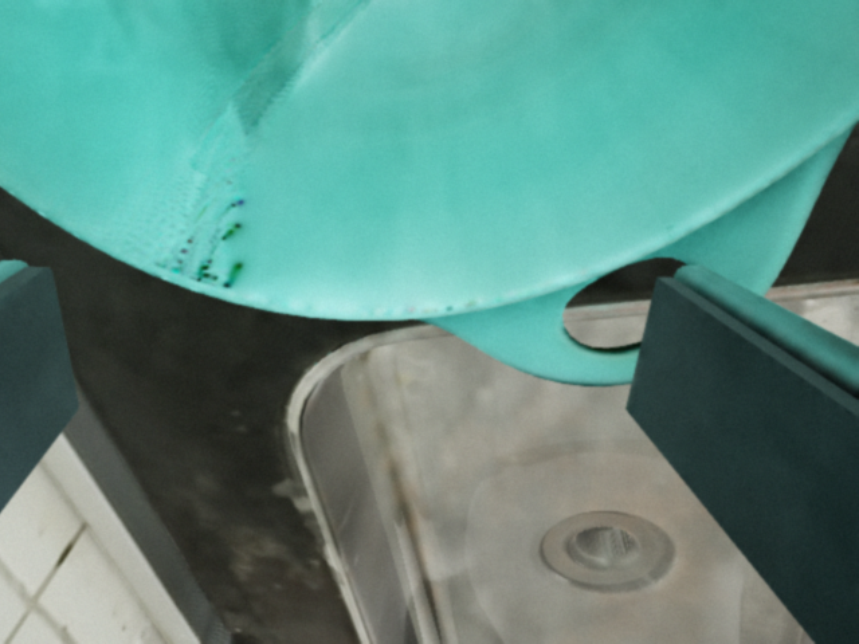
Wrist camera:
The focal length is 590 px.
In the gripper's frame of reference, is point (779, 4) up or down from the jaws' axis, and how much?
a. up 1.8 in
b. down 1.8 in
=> a.
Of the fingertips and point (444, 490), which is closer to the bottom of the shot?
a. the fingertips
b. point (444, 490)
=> b.
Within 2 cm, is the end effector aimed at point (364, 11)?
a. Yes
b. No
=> b.
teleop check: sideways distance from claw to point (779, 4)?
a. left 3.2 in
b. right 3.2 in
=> b.
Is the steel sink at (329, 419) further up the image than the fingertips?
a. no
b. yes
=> a.
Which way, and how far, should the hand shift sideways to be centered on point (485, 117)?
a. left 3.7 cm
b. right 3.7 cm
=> b.
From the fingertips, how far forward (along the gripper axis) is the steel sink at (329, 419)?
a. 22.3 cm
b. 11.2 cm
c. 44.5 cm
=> a.
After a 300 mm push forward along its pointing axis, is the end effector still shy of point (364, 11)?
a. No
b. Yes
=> a.
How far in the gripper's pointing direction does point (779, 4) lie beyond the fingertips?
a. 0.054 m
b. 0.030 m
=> a.
